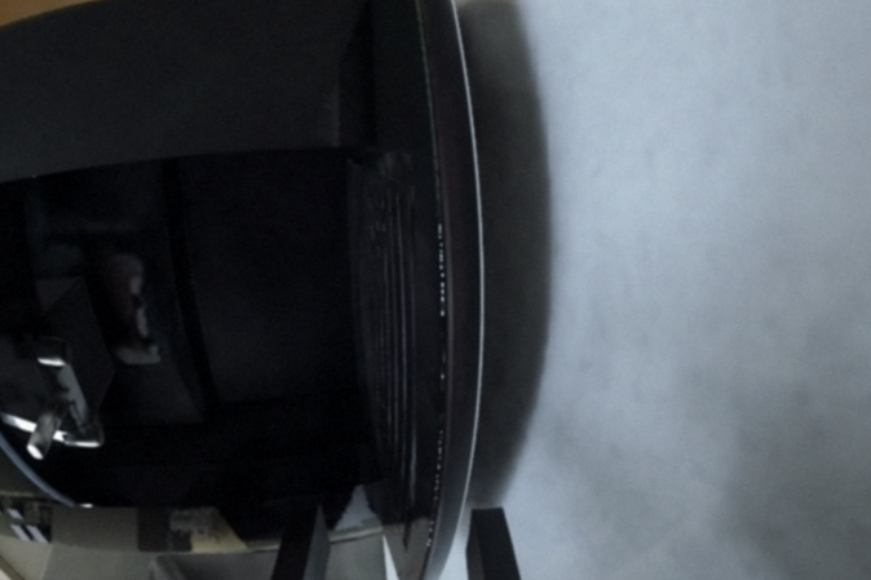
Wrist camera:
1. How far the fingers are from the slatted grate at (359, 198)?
roughly 120 mm
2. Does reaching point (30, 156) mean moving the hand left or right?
left
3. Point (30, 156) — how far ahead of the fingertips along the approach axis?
roughly 35 mm
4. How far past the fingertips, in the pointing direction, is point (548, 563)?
roughly 15 mm
